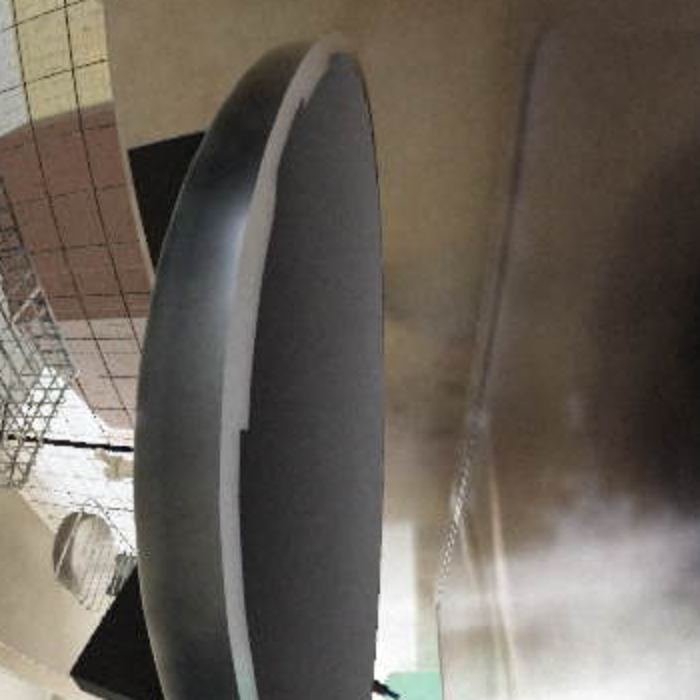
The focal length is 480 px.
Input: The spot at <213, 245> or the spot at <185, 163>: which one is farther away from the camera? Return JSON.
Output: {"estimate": "spot at <185, 163>"}
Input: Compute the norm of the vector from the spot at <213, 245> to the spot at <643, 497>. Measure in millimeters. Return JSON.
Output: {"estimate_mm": 106}
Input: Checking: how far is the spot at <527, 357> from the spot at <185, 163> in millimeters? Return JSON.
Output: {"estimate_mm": 155}
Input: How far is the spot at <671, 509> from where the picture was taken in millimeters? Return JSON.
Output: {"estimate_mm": 81}
